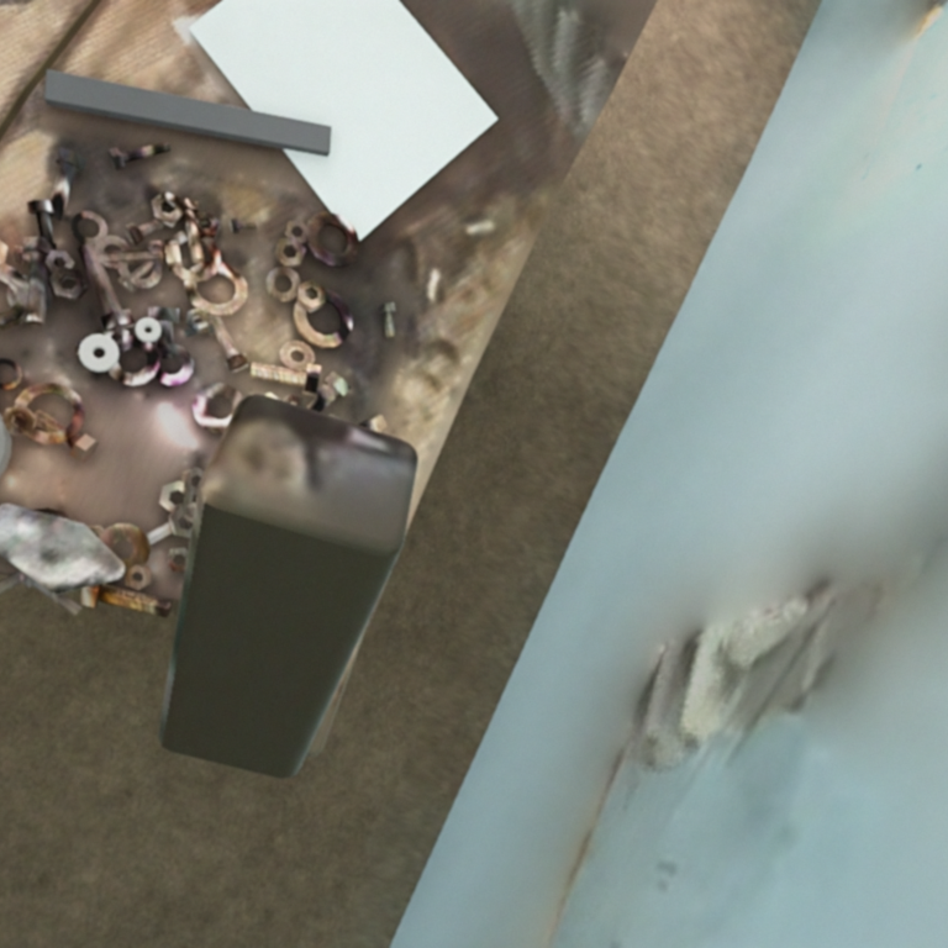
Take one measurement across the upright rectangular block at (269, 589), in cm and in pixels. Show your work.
True size ≈ 8.5 cm
Edge pixels: (186, 563), (368, 621)
Size in pixels = √((368 − 186)² + (621 − 563)²) = 191 px
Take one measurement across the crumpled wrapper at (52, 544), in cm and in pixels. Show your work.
True size ≈ 3.9 cm
Edge pixels: (29, 576), (71, 521)
Size in pixels = √((71 − 29)² + (576 − 521)²) = 69 px
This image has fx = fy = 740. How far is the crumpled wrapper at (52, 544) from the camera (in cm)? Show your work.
Distance = focal length × true size ÷ size in pixels = 740 × 3.9 ÷ 69 = 41.8 cm
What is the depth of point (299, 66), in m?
0.524
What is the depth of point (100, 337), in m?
0.461
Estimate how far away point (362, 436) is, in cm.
34.4
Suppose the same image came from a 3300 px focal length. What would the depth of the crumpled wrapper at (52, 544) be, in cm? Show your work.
Distance = focal length × true size ÷ size in pixels = 3300 × 3.9 ÷ 69 = 186.5 cm
